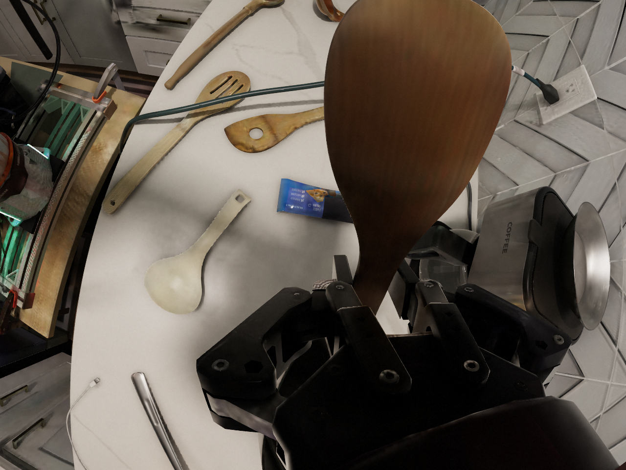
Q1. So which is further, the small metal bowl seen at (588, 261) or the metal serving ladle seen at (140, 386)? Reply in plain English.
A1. the metal serving ladle

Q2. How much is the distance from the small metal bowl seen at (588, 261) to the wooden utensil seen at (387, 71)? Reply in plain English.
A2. About 35.4 cm, straight-line.

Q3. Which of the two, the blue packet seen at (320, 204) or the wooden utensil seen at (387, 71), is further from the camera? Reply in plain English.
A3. The blue packet is the farther one.

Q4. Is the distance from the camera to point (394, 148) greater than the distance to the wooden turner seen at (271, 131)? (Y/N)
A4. N

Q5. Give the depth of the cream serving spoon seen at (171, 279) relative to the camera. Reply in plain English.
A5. Roughly 34.9 cm.

